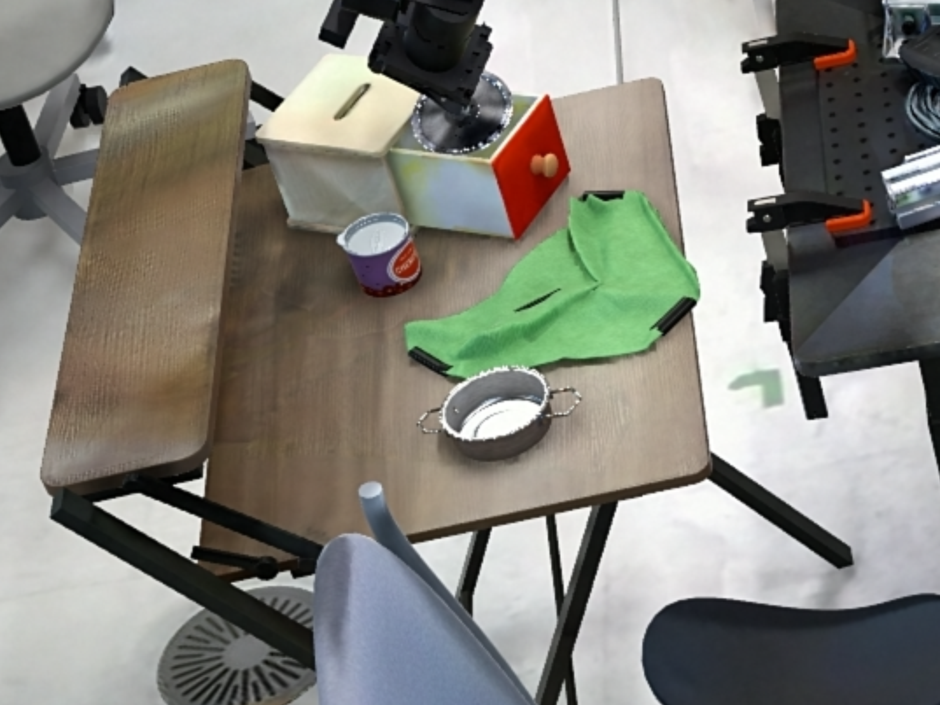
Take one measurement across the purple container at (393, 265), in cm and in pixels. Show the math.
Real size ≈ 6.0 cm
Endpoints: (357, 278), (418, 257)
Apparent size = √((418 - 357)² + (278 - 257)²) = 65 px
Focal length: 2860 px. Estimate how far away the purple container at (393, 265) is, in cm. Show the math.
Distance = focal length · real size / apparent size = 2860 · 6.0 / 65 = 264.0 cm
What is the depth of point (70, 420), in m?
2.423
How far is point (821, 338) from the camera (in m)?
2.378
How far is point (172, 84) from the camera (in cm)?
284.0
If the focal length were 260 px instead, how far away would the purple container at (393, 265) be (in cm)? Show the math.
Distance = focal length · real size / apparent size = 260 · 6.0 / 65 = 24.0 cm
